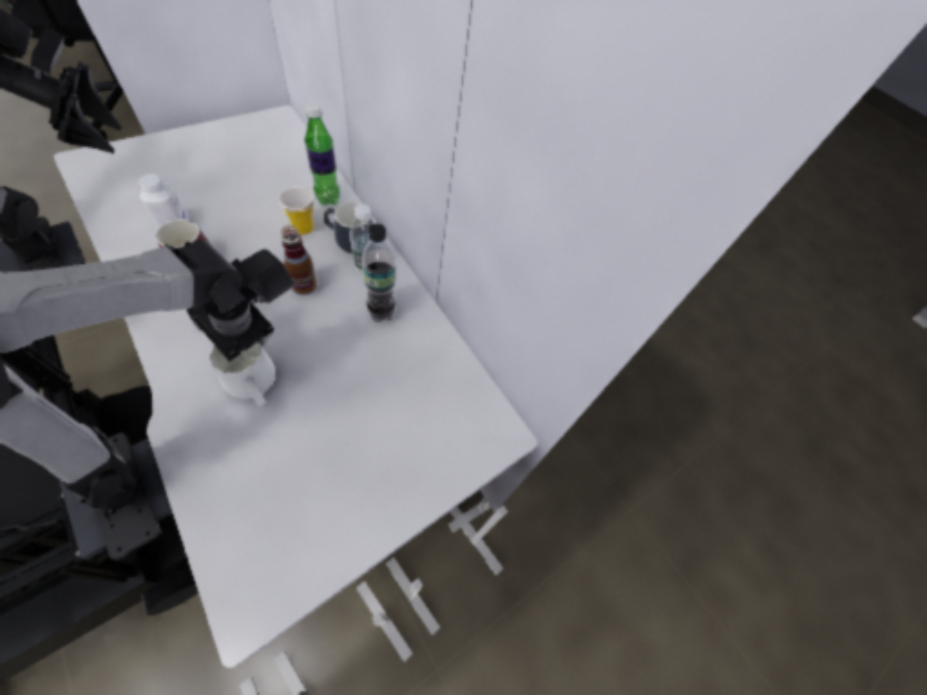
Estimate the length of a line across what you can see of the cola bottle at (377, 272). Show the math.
Actual span ≈ 6.3 cm
Opposite edges: (362, 272), (396, 272)
Span in pixels = 396 - 362 = 34 px
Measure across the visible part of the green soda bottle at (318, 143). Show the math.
Actual span ≈ 22.8 cm
Opposite edges: (313, 103), (327, 204)
Span in pixels = sqrt((327 - 313)^2 + (204 - 103)^2) = 102 px
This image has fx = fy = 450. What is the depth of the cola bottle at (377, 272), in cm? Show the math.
Distance = focal length * actual span / span in pixels = 450 * 6.3 / 34 = 83.4 cm
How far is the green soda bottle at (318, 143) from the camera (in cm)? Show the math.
Distance = focal length * actual span / span in pixels = 450 * 22.8 / 102 = 100.6 cm
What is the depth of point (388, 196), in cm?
97.4
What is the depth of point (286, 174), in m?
1.154
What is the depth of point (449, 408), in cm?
86.8
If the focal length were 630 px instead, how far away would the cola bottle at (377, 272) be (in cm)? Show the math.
Distance = focal length * actual span / span in pixels = 630 * 6.3 / 34 = 116.7 cm
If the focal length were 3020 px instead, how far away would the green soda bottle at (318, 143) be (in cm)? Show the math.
Distance = focal length * actual span / span in pixels = 3020 * 22.8 / 102 = 675.1 cm
